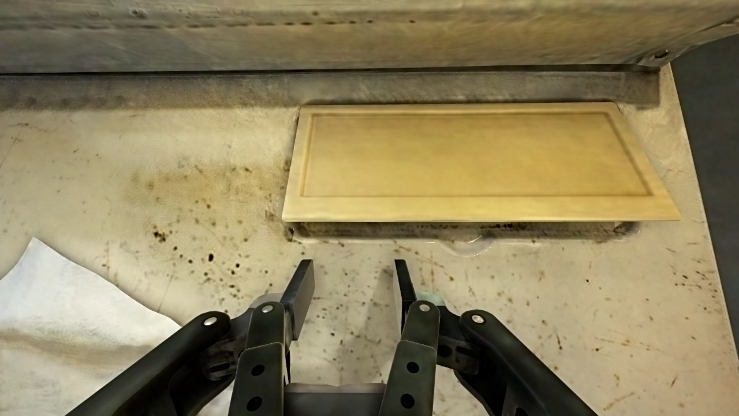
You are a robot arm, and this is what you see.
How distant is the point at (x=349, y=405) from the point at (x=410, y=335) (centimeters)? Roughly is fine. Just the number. 3
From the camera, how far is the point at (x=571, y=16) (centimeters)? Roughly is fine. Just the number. 12
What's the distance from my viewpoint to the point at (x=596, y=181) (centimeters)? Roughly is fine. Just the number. 14
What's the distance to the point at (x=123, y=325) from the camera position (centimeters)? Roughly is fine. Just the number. 13
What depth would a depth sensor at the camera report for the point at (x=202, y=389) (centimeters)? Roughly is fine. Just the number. 9
